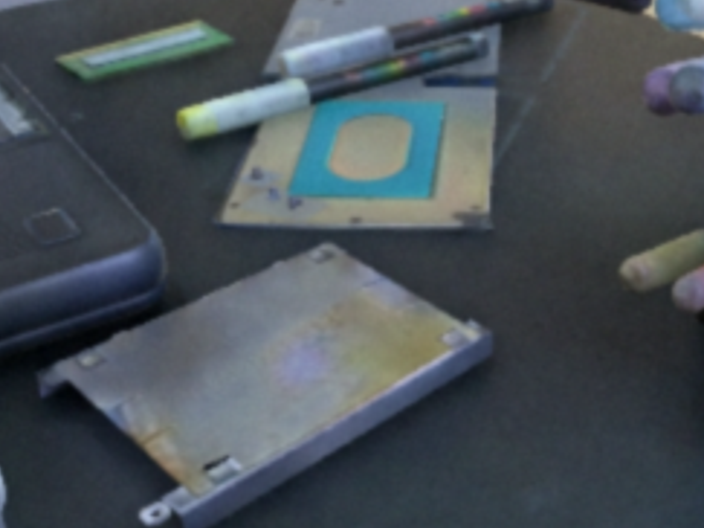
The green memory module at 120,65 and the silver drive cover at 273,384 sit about 25 centimetres from each other.
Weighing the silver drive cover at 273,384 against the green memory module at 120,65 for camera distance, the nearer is the silver drive cover.
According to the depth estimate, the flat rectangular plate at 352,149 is 46 centimetres from the camera.
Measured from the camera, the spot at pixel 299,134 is 47 centimetres away.
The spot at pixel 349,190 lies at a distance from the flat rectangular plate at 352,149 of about 3 centimetres.
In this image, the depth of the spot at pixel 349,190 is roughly 43 centimetres.
